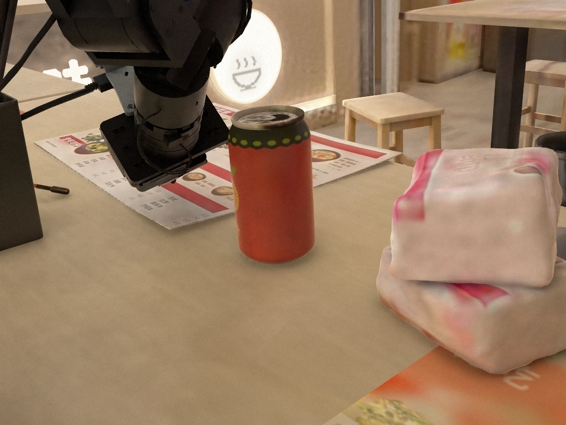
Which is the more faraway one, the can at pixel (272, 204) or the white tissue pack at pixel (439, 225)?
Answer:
can
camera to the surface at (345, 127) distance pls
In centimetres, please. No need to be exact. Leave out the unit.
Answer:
234
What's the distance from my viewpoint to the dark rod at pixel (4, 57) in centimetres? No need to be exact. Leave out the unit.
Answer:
56
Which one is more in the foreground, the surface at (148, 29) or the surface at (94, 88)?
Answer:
surface at (148, 29)
